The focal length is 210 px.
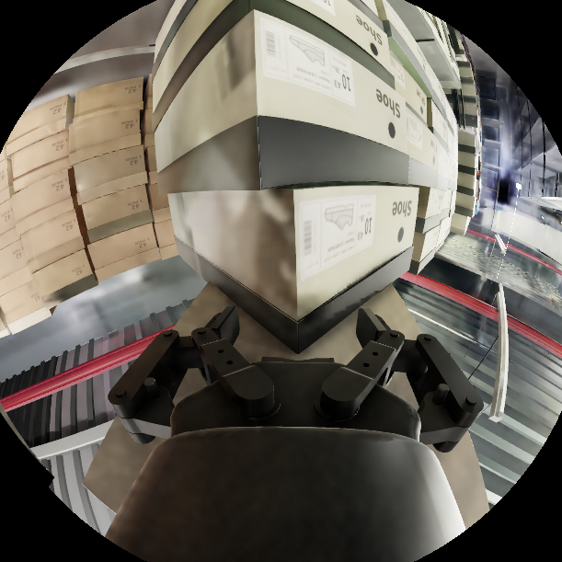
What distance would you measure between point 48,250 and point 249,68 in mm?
638

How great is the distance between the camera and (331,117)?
0.370ft

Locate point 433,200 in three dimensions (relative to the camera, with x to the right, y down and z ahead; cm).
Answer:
(40.4, -21.5, 43.4)

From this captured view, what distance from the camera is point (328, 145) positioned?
11.7cm

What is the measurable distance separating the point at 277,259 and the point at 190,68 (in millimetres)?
203

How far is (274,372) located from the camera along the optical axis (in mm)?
76

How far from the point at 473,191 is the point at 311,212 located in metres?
1.202

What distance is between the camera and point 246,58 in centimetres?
6.7

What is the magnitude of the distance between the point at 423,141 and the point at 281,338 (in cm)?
38.3

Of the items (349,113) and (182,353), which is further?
(349,113)

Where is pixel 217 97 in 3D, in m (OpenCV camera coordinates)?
(-0.041, -0.121, 0.099)

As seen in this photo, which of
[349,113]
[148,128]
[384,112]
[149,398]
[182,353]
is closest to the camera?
[149,398]

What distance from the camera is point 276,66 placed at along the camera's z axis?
0.073 meters

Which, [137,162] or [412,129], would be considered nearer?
[412,129]

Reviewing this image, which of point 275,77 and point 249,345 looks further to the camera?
point 249,345

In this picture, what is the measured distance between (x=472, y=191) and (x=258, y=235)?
121.8 cm

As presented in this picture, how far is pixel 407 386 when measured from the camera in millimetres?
112

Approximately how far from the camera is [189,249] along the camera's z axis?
293mm

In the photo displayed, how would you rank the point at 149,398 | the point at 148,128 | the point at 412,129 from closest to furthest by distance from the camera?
the point at 149,398, the point at 412,129, the point at 148,128

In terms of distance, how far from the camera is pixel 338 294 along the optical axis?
6.23 inches

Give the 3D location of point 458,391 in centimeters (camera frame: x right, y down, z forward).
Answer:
(6.5, 4.0, 5.1)

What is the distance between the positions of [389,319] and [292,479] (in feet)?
0.614

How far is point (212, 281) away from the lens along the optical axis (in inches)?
9.61
